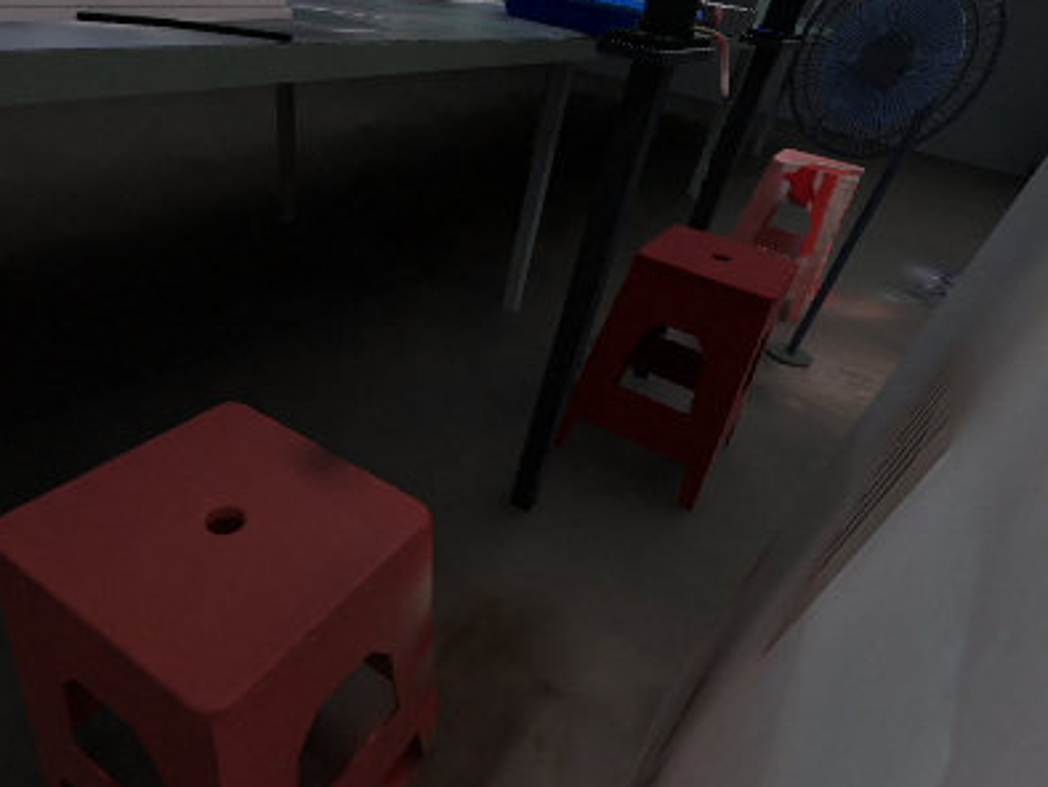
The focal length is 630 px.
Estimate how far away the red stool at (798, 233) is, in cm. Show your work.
Actual size ~ 29.6 cm
Edge pixels: (743, 210), (831, 247)
Apparent size = sqrt((831 - 743)**2 + (247 - 210)**2) = 95 px
Distance from the camera = focal length * actual size / apparent size = 630 * 29.6 / 95 = 196.3 cm
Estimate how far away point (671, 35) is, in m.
0.74
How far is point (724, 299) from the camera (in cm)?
111.8
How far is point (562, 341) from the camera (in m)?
1.02
